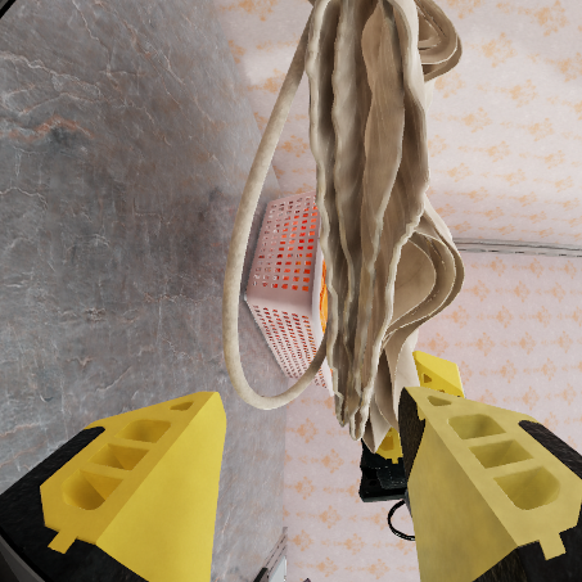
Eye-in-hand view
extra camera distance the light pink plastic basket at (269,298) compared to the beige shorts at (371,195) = 0.34 m
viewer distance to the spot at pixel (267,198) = 0.55 m
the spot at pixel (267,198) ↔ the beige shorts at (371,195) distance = 0.48 m
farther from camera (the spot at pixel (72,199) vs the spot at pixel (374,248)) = the spot at pixel (72,199)
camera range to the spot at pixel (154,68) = 0.22 m
